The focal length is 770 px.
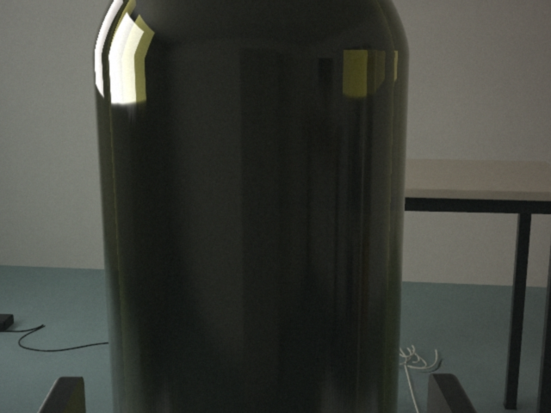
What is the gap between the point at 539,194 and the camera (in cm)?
176.2

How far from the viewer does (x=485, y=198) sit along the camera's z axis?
177.8cm

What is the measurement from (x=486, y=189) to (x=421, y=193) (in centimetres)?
14.9

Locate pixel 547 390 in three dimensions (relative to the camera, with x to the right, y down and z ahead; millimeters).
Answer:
(673, 454, 1912)

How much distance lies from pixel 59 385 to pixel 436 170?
1907 mm

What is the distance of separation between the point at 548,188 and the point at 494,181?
0.434 feet

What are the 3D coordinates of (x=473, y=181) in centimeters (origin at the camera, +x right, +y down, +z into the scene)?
(48.4, -6.2, 188.4)

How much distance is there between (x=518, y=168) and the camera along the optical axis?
2061 mm

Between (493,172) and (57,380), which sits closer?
(57,380)

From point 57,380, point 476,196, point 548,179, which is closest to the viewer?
point 57,380

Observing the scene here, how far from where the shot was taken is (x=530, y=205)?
1.820 metres

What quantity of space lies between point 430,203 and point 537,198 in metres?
0.240

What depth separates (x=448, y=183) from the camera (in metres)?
1.851

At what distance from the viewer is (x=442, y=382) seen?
181mm

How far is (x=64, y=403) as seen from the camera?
171 mm

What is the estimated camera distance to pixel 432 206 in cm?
184.2

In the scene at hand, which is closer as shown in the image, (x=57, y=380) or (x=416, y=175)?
(x=57, y=380)

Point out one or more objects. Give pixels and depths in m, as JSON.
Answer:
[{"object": "side table", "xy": [444, 178], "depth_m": 1.916}]
